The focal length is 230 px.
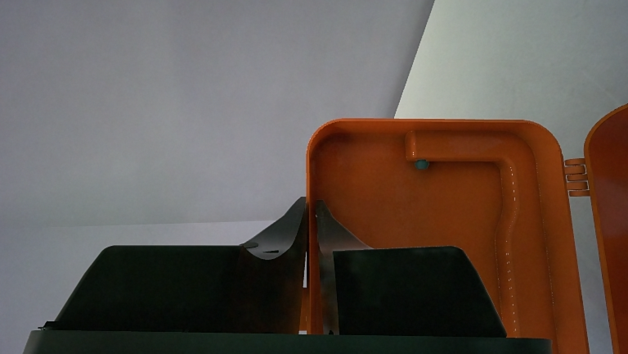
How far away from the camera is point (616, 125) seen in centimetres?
13.2

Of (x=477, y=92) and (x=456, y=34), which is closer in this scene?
(x=477, y=92)

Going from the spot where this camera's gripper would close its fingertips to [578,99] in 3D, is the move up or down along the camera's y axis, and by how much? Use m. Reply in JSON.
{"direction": "up", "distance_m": 0.087}

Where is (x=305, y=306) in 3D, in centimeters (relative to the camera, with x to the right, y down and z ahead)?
(-0.5, 7.0, 12.8)

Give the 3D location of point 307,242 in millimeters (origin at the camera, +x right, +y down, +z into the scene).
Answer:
(-3, 37, 131)

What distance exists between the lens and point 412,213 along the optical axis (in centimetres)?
16.0

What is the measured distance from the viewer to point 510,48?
292mm

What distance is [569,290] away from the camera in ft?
0.450

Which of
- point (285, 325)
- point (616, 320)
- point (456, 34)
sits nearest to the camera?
point (285, 325)

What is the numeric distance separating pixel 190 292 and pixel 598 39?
14.52 inches

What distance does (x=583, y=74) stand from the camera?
0.750ft

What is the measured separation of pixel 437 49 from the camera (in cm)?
40.3

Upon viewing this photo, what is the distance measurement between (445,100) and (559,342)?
0.339 m

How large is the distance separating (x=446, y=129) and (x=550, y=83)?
205mm

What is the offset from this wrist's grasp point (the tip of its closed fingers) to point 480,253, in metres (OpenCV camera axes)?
(0.114, 0.041, 0.014)

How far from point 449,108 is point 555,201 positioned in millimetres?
273

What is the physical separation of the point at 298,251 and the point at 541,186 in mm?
168

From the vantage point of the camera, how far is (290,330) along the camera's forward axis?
74 millimetres

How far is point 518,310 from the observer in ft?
0.475

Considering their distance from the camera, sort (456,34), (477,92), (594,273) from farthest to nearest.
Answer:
(456,34), (477,92), (594,273)

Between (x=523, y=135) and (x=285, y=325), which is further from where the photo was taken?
(x=523, y=135)

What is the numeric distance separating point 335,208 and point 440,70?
0.370m

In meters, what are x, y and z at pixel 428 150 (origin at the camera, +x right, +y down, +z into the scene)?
(0.076, -0.018, 0.155)

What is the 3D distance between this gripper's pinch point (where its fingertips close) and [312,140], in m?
0.033

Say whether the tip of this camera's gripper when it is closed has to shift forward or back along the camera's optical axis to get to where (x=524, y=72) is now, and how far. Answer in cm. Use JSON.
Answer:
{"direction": "forward", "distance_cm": 13.3}

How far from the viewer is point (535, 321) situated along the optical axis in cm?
14.4

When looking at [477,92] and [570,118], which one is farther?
[477,92]
